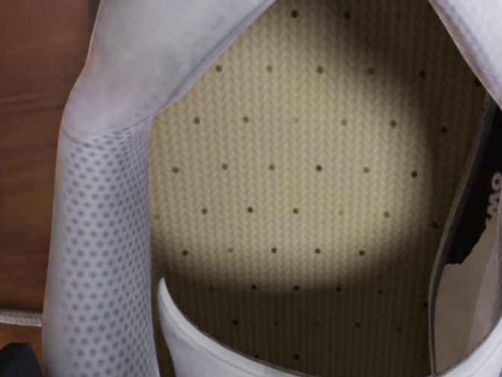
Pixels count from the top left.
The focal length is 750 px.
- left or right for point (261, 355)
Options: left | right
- left
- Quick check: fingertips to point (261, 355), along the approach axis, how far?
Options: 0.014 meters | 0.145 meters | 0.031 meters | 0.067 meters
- 0.067 meters
